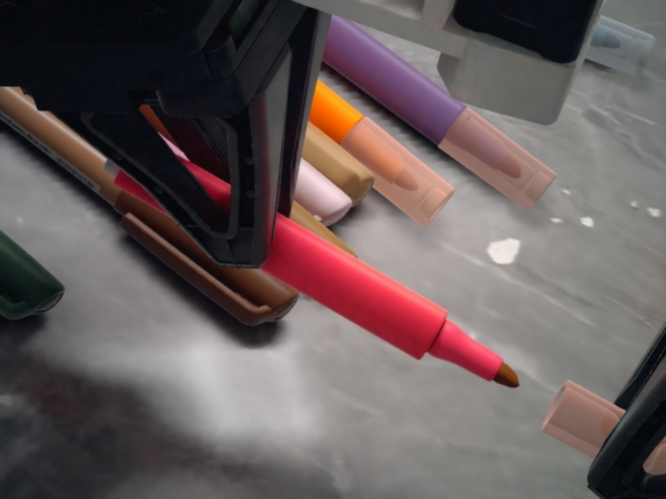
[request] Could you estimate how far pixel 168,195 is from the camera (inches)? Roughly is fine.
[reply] ~25 inches.
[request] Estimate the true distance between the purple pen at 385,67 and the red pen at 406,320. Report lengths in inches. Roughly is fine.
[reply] ~5 inches.
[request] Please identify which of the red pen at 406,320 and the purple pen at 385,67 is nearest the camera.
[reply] The red pen.
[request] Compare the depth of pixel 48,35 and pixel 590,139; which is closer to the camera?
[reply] Pixel 48,35.
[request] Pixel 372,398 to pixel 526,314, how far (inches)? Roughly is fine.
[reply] ~3 inches.
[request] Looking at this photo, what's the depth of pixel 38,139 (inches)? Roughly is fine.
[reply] ~27 inches.
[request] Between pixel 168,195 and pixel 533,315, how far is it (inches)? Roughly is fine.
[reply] ~6 inches.
